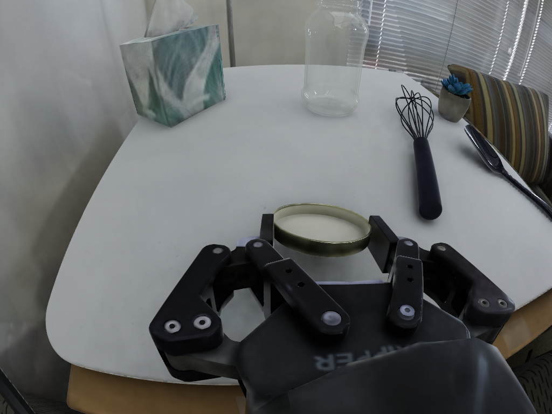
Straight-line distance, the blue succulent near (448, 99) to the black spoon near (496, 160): 0.137 meters.
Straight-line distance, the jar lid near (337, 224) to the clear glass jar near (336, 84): 0.218 meters.
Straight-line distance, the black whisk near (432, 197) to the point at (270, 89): 0.333 meters.
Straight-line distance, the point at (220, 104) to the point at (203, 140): 0.111 meters.
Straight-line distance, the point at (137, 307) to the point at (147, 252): 0.049 meters.
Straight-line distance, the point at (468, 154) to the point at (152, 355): 0.434 meters.
